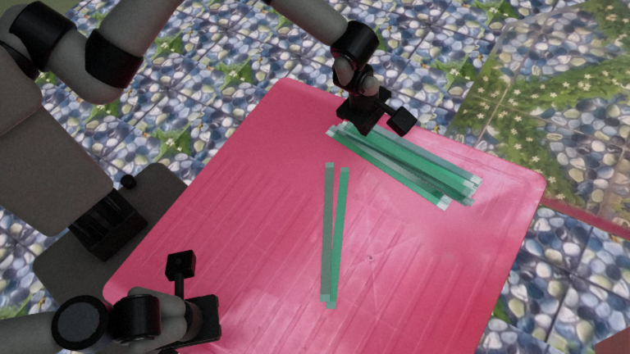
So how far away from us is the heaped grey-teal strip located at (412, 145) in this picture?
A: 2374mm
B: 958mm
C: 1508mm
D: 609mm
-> B
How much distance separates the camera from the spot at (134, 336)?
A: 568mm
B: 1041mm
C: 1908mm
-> A
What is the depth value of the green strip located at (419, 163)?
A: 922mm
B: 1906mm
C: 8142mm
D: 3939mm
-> A
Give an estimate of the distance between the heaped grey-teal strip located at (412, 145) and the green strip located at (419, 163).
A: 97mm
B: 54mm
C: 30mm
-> B
